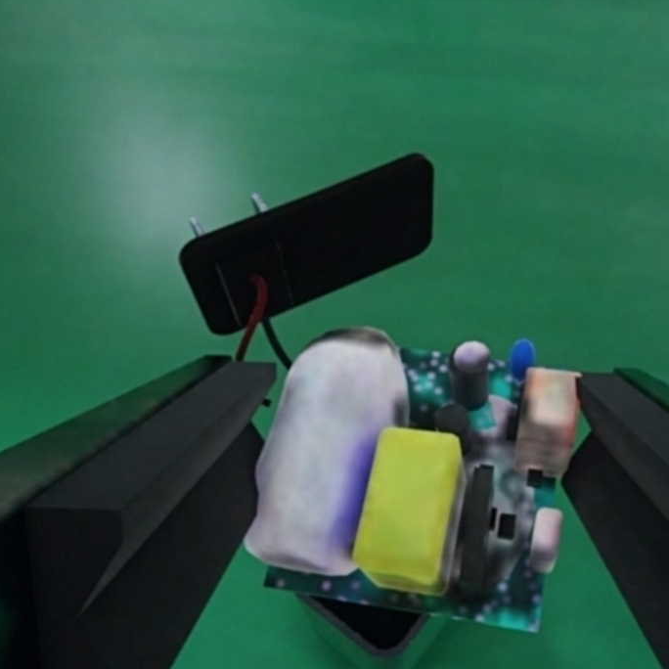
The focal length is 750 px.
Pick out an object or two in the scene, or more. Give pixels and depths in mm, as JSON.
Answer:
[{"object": "circuit board", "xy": [352, 521], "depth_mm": 109}]

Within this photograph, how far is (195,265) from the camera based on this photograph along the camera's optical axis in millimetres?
134

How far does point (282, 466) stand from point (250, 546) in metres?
0.013

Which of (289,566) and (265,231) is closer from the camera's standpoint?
(289,566)

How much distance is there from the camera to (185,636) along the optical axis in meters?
0.076

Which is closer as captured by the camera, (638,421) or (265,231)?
(638,421)

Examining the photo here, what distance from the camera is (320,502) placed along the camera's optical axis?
4.30 inches

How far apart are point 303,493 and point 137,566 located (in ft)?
0.126

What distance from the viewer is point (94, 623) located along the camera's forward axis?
0.064 m

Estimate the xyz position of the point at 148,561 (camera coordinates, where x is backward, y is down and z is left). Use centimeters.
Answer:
(-7.7, 2.3, 1.9)

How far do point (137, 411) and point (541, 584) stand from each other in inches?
2.74

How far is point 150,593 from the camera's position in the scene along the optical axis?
0.074 m

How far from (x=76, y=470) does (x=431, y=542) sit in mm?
52

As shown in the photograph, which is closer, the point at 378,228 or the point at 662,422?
the point at 662,422

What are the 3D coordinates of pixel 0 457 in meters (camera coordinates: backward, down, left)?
(-0.071, 0.012, 0.030)

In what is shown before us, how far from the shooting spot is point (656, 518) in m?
0.084

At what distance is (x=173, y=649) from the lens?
7.3 centimetres

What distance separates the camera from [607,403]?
0.321ft
